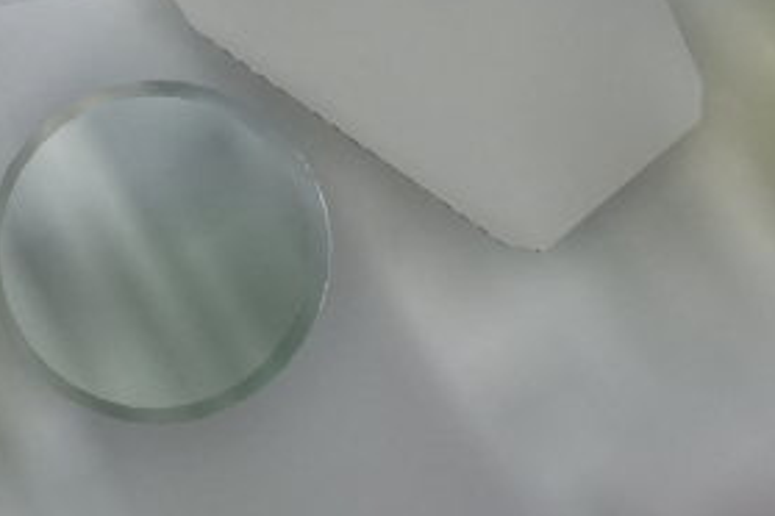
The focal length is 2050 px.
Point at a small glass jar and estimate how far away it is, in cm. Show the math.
Location: (120, 281)
Edges: (80, 404), (233, 99)
Span in the image = √((233 − 80)² + (404 − 99)²) = 341 px
Physical span ≈ 5.4 cm
Distance from the camera = focal length × physical span / span in the image = 2050 × 5.4 / 341 = 32.5 cm
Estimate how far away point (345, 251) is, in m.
0.357
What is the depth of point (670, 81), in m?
0.347
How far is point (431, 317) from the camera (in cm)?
35.5
